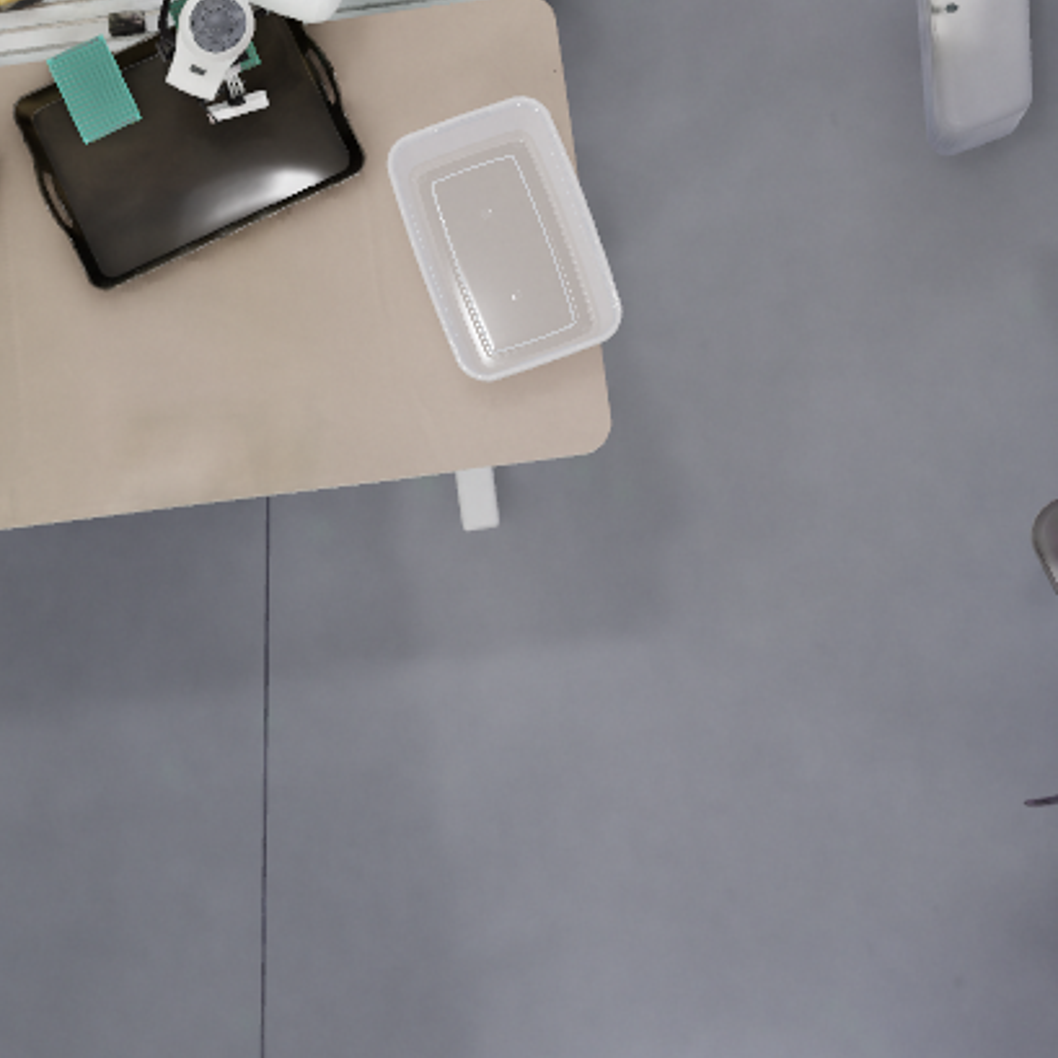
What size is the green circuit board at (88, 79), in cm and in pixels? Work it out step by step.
Physical span ≈ 12.1 cm
Edge pixels: (73, 46), (113, 131)
Span in the image = √((113 − 73)² + (131 − 46)²) = 94 px
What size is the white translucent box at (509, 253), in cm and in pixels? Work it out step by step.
Physical span ≈ 33.1 cm
Edge pixels: (459, 116), (549, 361)
Span in the image = √((549 − 459)² + (361 − 116)²) = 261 px
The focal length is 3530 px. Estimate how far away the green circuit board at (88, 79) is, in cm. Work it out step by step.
Depth = focal length × physical span / span in the image = 3530 × 12.1 / 94 = 454.4 cm
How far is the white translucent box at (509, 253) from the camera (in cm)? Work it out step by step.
Depth = focal length × physical span / span in the image = 3530 × 33.1 / 261 = 447.7 cm
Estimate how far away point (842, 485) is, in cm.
529.4
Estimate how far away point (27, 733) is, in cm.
533.1
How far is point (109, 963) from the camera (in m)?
5.264
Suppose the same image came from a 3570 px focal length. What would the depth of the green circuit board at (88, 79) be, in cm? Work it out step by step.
Depth = focal length × physical span / span in the image = 3570 × 12.1 / 94 = 459.5 cm
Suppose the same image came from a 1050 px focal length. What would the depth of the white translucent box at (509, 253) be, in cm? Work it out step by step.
Depth = focal length × physical span / span in the image = 1050 × 33.1 / 261 = 133.2 cm
